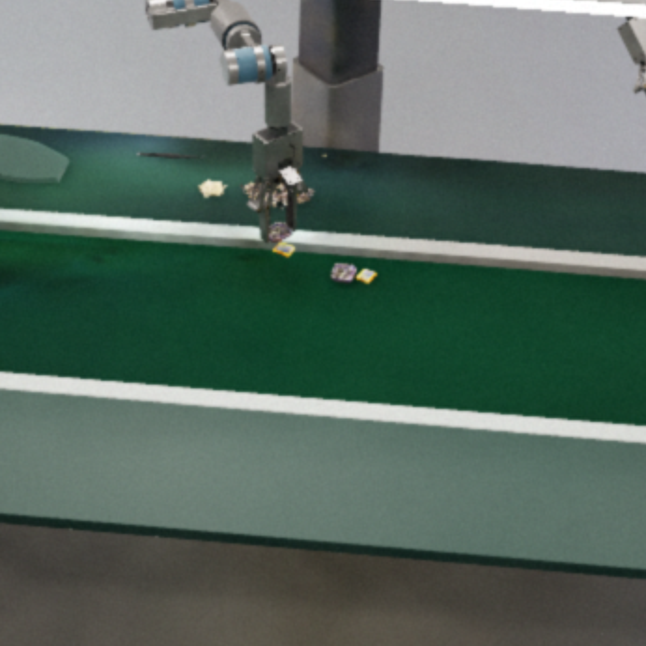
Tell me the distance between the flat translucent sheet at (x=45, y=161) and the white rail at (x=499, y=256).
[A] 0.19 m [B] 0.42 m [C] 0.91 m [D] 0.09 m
C
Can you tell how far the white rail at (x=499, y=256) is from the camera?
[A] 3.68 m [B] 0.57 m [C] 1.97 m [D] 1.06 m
A
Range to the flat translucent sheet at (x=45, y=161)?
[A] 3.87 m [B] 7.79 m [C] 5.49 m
A
